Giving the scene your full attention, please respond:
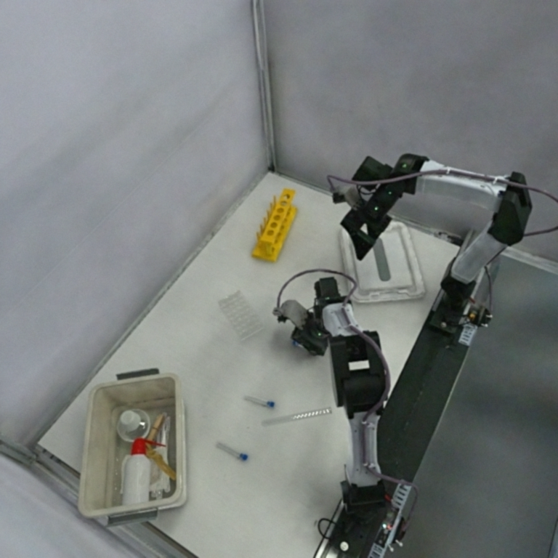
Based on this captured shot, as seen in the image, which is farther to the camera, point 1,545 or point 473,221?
point 473,221

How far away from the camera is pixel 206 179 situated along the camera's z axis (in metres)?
1.476

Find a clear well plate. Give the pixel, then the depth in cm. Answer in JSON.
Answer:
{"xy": [225, 303], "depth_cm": 136.6}

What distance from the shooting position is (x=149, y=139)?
1.181 m

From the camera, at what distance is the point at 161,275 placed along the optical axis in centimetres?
146.5

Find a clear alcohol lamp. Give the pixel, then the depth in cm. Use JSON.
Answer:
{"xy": [140, 431], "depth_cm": 113.9}

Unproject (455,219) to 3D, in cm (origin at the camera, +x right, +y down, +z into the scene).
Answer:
(56.9, -19.3, 152.6)

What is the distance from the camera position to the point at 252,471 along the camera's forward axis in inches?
44.35

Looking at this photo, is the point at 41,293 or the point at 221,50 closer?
the point at 41,293

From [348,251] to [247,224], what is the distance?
0.353m

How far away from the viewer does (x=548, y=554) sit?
3.404 ft

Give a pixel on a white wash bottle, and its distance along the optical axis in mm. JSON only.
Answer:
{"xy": [131, 489], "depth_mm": 1044}

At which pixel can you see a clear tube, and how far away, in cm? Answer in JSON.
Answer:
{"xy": [301, 415], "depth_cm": 118.0}

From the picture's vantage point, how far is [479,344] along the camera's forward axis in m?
1.284

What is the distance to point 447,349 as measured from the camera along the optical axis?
127.9 centimetres

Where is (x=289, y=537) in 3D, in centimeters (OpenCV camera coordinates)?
(2.3, 56.7, 104.2)

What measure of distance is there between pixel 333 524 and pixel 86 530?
51.5 centimetres

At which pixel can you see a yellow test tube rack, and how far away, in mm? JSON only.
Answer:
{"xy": [267, 239], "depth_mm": 1422}

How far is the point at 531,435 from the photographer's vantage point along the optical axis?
1.137m

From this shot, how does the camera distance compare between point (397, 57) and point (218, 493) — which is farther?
point (397, 57)

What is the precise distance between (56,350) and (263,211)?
77.7cm

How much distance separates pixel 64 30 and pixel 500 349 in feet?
4.084
